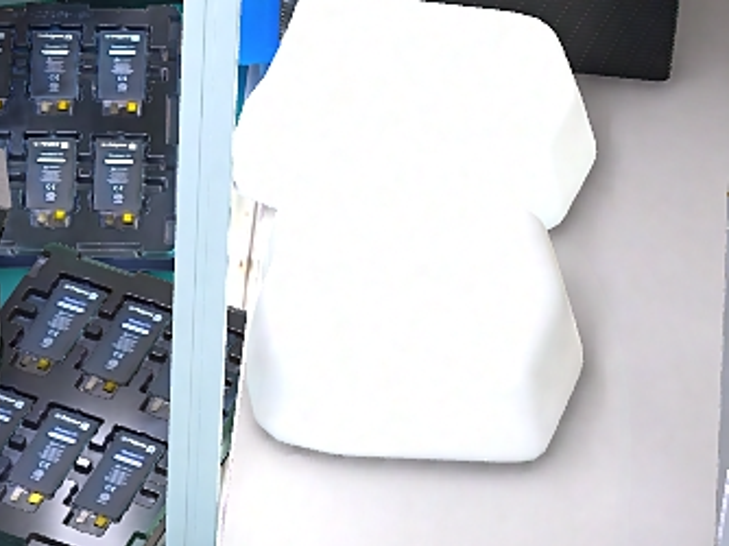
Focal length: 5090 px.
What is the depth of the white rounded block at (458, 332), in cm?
414.6
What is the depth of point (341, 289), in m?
4.05
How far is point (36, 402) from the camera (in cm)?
436.0
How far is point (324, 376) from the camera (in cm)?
402.2
